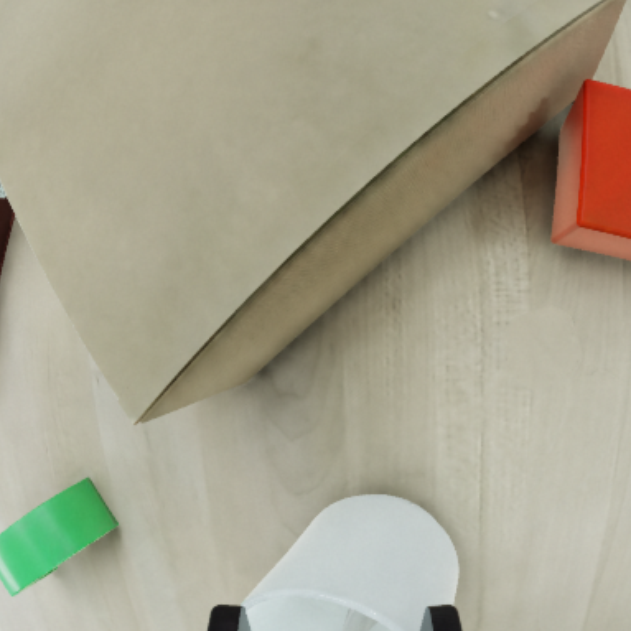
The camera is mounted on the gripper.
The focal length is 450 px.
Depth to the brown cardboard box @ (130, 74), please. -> About 137 mm from the camera.
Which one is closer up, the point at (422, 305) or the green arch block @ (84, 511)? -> The point at (422, 305) is nearer.
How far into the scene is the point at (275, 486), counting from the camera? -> The camera is 222 mm from the point at (275, 486).
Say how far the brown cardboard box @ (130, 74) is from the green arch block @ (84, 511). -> I'd say 263 mm.
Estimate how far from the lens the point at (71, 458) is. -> It's 283 mm away.
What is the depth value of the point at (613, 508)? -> Roughly 161 mm.
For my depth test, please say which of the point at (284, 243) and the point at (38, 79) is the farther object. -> The point at (38, 79) is more distant.
